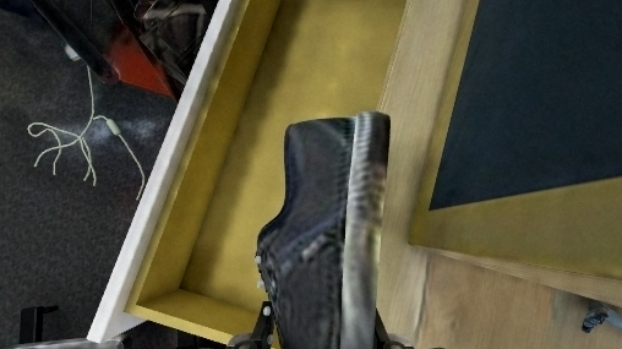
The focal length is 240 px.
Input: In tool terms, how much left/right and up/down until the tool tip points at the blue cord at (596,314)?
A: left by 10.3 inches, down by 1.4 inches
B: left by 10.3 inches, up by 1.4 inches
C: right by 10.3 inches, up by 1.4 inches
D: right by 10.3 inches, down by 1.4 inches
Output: D
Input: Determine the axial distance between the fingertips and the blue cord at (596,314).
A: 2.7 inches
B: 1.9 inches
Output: B
